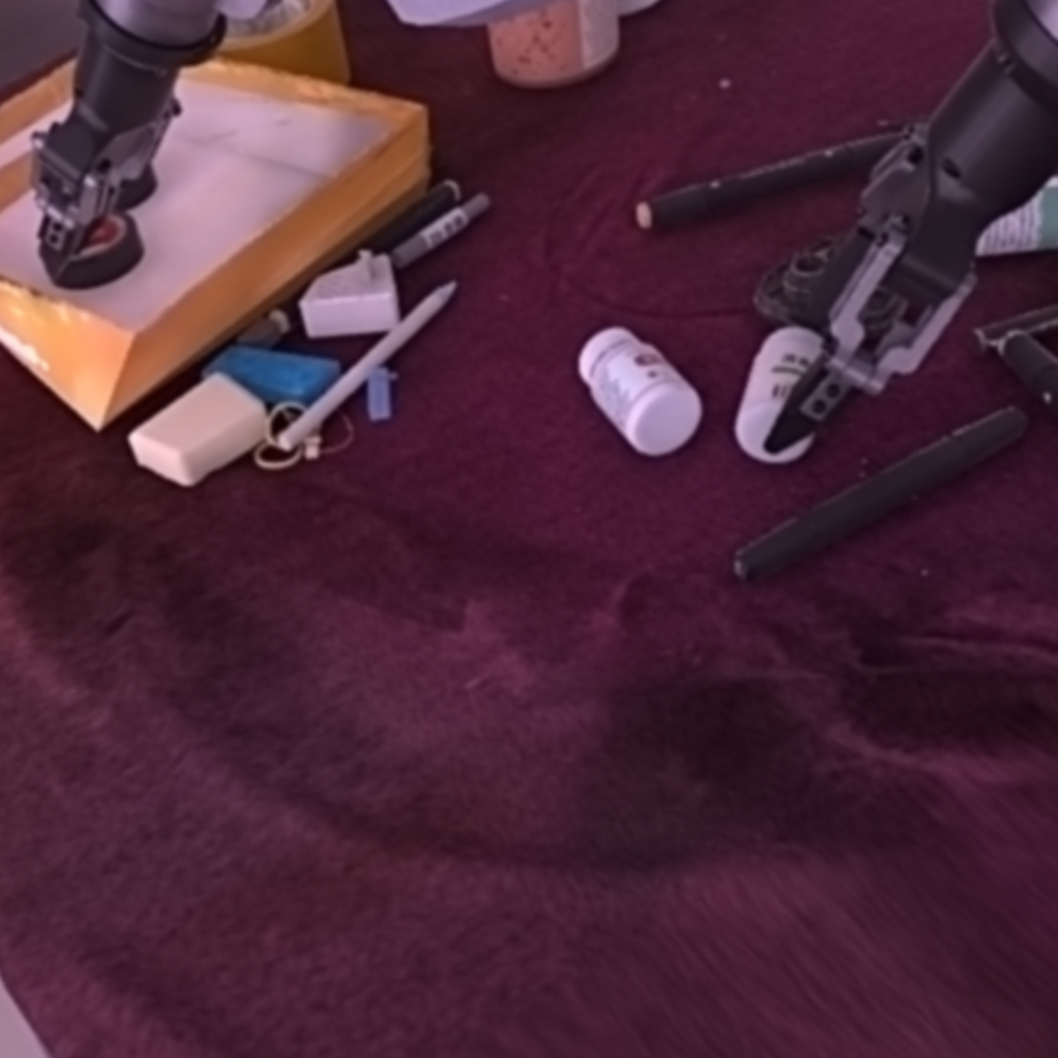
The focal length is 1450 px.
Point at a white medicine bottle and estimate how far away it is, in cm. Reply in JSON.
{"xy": [647, 385], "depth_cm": 64.7}
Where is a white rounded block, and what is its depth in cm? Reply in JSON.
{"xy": [192, 440], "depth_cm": 70.7}
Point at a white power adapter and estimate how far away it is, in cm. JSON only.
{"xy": [346, 297], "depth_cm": 76.4}
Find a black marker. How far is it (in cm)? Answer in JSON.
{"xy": [884, 493], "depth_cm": 60.4}
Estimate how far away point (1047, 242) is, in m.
0.701
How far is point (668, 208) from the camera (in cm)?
78.4
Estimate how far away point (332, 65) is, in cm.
95.5
